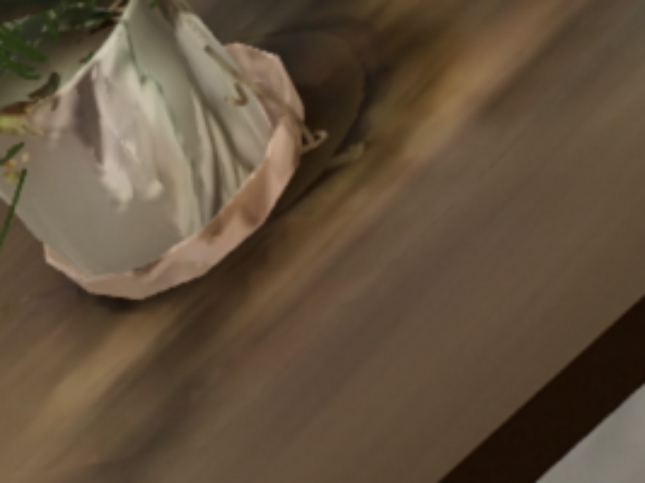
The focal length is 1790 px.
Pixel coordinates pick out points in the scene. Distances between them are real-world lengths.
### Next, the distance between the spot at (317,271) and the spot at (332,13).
around 13.5 centimetres

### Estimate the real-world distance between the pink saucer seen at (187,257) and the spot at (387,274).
around 8.0 centimetres

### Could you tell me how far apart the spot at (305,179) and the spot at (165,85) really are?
around 6.1 centimetres

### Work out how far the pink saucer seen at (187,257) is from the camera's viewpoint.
around 60.2 centimetres

